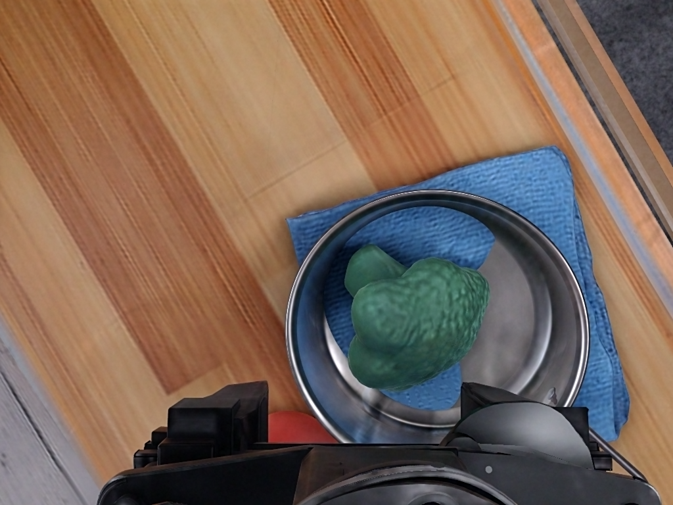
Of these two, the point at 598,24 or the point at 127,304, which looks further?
the point at 598,24

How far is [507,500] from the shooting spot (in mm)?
71

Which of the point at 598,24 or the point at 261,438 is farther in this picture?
the point at 598,24

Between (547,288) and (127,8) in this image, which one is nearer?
(547,288)

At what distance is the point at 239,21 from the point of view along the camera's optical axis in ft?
0.792

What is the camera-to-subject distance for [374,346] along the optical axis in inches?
7.46

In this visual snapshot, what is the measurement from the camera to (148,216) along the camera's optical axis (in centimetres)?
25.9

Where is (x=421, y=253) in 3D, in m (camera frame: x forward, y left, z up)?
(0.230, -0.031, 0.000)

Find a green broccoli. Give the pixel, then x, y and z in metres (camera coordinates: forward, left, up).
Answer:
[395,300], at (0.185, -0.017, -0.014)

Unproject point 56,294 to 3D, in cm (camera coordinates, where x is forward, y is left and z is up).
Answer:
(27.1, 11.9, -1.8)

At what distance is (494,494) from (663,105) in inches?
32.01

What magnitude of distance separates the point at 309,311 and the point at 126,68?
12.2 cm

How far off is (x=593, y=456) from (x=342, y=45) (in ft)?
0.542

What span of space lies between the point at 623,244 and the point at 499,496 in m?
0.179

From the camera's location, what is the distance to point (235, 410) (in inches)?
5.42

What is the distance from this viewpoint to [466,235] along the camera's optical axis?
22.6cm

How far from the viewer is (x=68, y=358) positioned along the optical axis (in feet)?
0.899

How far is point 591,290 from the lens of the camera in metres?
0.226
